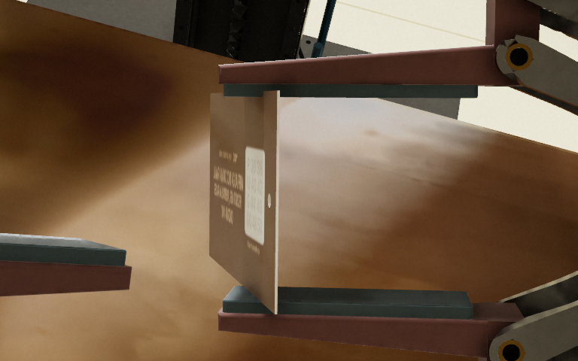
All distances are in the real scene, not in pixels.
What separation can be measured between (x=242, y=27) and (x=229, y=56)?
41 millimetres

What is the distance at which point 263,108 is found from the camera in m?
0.232

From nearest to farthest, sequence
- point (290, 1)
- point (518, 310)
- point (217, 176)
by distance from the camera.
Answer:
point (518, 310), point (217, 176), point (290, 1)

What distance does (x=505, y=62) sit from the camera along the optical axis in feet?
0.723

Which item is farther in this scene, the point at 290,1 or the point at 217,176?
the point at 290,1

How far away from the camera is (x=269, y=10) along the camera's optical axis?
1.086 metres

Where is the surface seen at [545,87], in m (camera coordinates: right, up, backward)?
(0.057, 0.021, -0.220)

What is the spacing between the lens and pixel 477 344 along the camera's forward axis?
231 mm

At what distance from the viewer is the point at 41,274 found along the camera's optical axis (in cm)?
17.4

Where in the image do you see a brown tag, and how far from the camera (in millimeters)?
(231, 241), 271 millimeters

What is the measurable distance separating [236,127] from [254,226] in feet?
0.108

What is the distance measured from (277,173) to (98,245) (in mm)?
48

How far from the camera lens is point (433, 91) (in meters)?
0.228

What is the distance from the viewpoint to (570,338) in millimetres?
224

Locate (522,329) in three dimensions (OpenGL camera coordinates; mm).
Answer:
(53, -34, -225)

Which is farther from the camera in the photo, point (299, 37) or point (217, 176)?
point (299, 37)

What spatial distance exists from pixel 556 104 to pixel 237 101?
82 mm

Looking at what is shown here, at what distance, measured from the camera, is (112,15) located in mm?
1249
